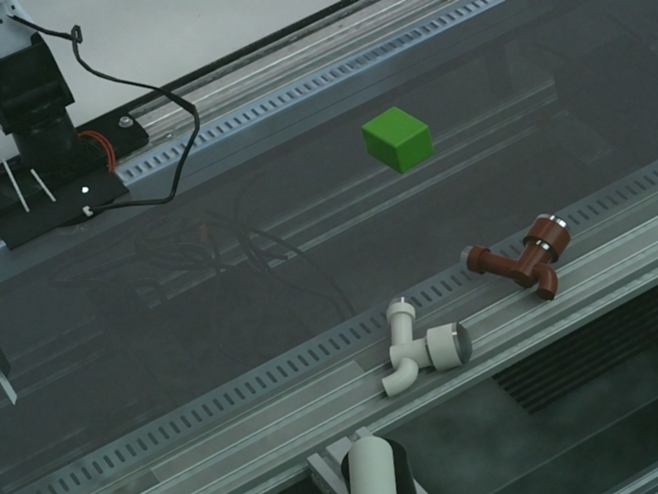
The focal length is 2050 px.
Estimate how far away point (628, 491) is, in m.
2.175
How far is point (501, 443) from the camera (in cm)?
213.1
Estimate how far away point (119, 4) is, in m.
2.431
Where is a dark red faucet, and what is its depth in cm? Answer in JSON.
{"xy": [547, 245], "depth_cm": 188.7}
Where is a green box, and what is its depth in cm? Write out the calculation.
Pixel: (387, 131)
Endpoints: (381, 113), (414, 166)
Apparent span = sqrt((414 - 381)**2 + (166 - 113)**2) = 62 px
Actual span ~ 6.7 cm
Depth = focal length * actual span / apparent span = 2050 * 6.7 / 62 = 221.5 cm
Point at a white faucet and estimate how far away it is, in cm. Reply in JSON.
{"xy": [443, 341], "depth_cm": 181.2}
